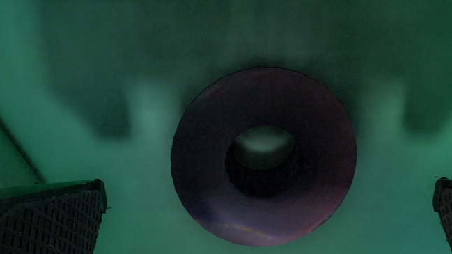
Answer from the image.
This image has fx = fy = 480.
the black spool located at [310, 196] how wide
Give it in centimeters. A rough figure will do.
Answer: Maybe 3 centimeters.
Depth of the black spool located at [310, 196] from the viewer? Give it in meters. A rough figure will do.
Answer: I'd say 0.09 meters.
